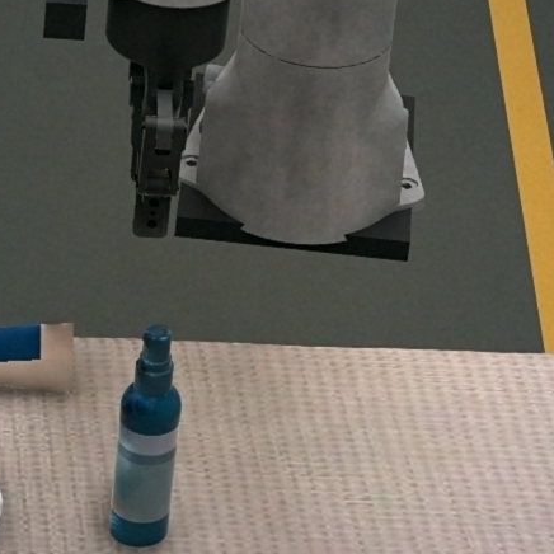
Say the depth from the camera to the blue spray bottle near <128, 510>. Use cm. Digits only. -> 226
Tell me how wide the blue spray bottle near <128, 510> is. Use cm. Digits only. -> 4
